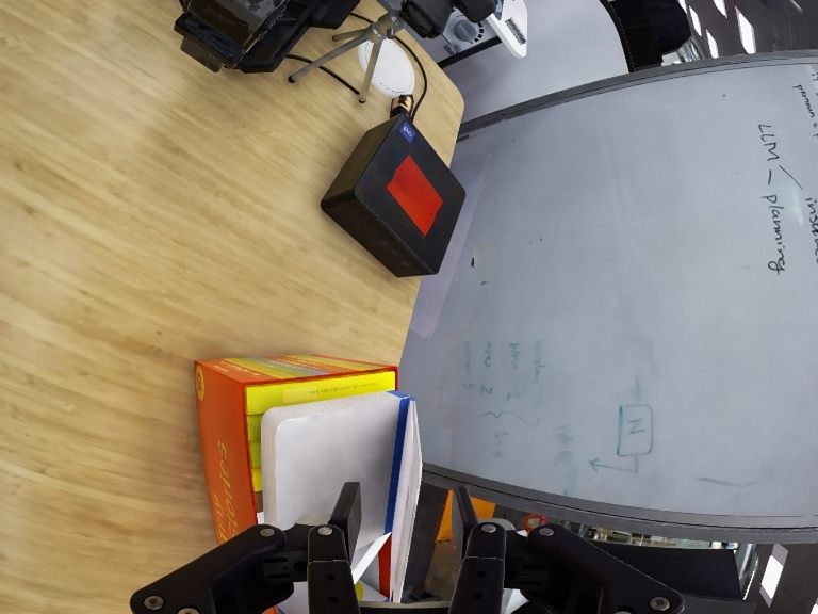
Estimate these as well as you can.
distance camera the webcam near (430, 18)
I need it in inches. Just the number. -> 8.0
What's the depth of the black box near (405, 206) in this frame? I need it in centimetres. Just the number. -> 30.6
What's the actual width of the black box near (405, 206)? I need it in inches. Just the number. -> 4.9
